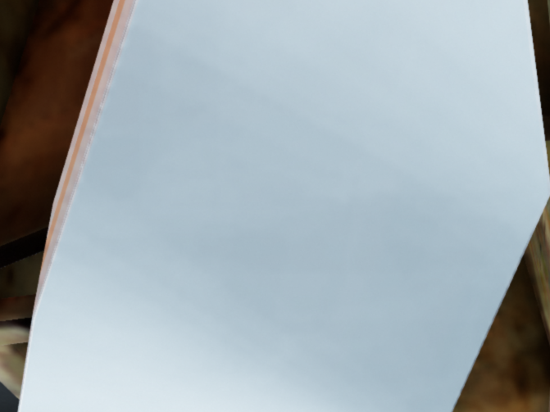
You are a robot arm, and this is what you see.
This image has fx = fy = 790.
**Question:** How far away from the viewer does the surface at [198, 244] sit? Use centimeters.
**Answer:** 6.3cm

**Question:** which one is more distant the surface at [470, 310] or the surface at [55, 65]
**Answer:** the surface at [55, 65]

**Question:** Which is closest to the camera between the surface at [79, 374] and the surface at [525, 272]?
**Answer:** the surface at [79, 374]

